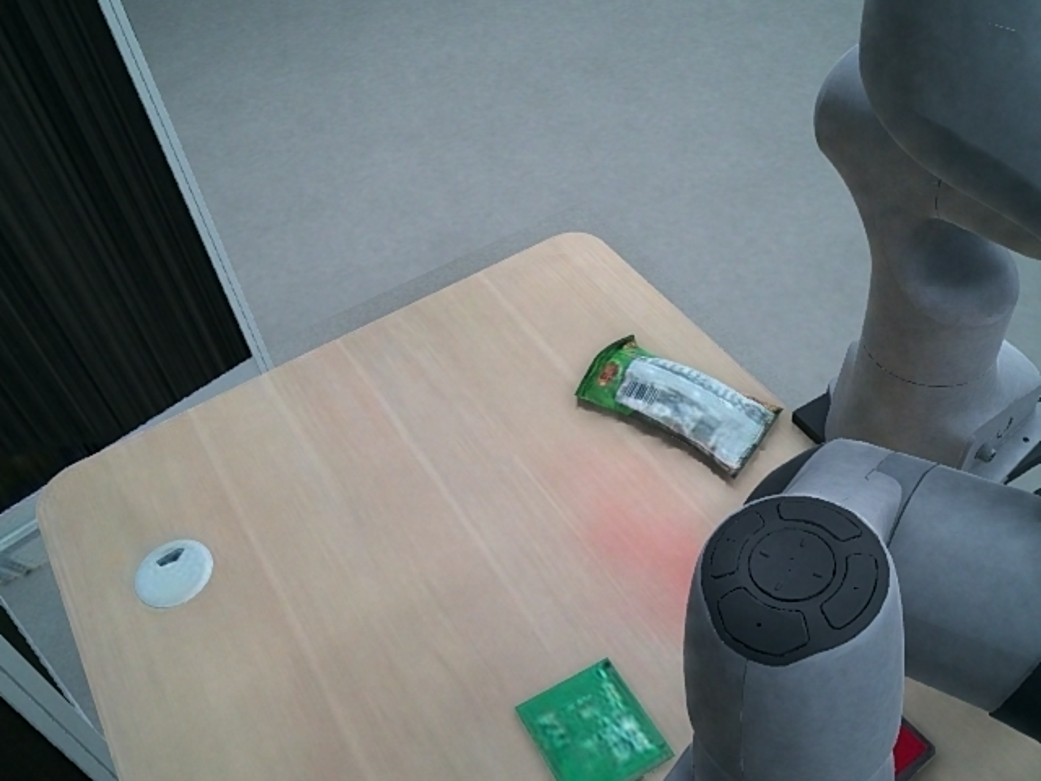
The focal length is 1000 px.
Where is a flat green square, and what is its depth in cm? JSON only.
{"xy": [574, 734], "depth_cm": 80.4}
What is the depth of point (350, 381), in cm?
110.5
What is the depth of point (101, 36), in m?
1.56
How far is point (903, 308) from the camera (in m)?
0.78
